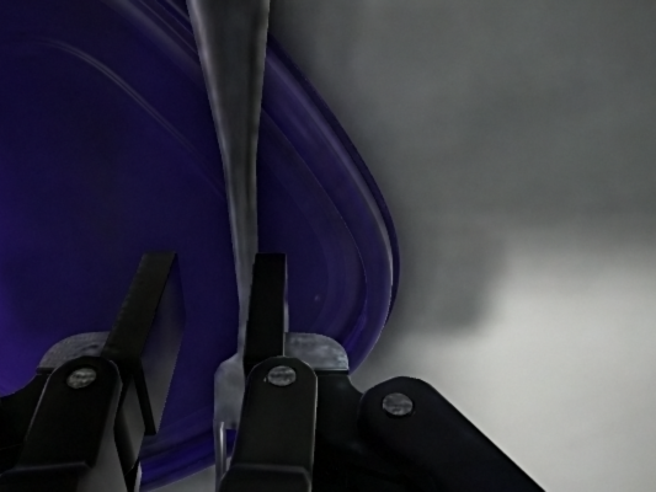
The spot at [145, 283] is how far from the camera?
Roughly 126 mm from the viewpoint.
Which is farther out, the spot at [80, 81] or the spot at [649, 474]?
The spot at [649, 474] is the farther one.
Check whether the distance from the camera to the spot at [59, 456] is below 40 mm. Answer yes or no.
no
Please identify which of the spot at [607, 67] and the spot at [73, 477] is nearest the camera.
the spot at [73, 477]
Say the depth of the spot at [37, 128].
Its depth is about 148 mm.
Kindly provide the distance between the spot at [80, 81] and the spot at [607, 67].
About 126 mm.
